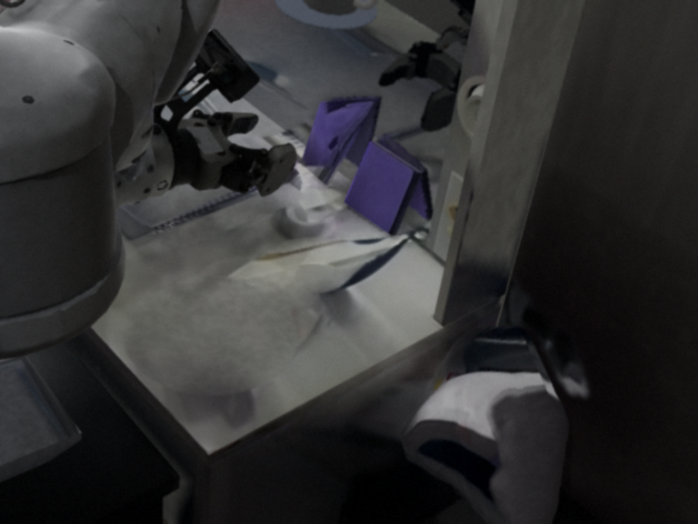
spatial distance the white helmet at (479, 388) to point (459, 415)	3.4 centimetres
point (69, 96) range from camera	45.1 centimetres
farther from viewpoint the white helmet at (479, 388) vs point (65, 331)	the white helmet at (479, 388)
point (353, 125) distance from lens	121.7 centimetres
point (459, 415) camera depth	108.8 centimetres
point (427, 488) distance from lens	116.8 centimetres
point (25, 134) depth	43.4 centimetres
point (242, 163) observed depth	113.4 centimetres
